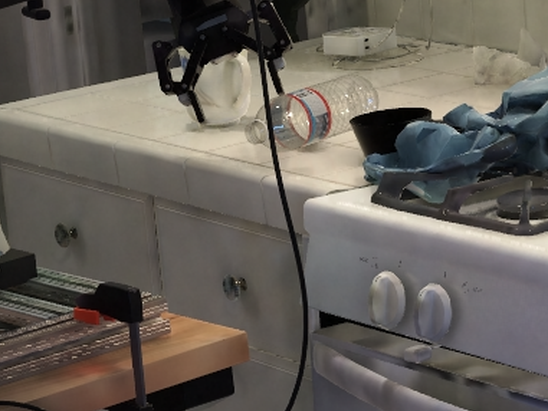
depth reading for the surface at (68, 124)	11 feet
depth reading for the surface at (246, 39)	9 feet
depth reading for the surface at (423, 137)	9 feet
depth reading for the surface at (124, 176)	10 feet
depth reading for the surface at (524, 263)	8 feet
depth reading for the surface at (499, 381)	8 feet
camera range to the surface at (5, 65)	15 feet
